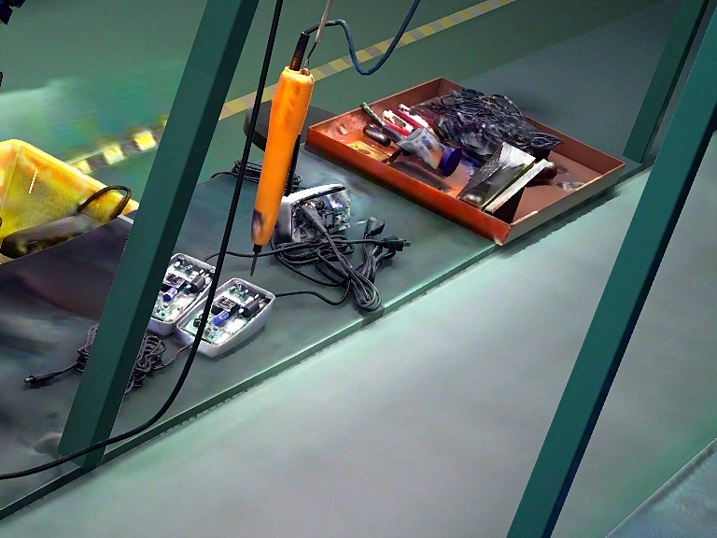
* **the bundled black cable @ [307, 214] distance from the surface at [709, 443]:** 0.67 m
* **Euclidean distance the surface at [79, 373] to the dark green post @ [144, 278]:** 0.35 m
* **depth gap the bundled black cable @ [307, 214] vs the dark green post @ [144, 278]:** 0.91 m
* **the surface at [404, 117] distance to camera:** 4.65 m
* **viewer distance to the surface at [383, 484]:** 3.40 m
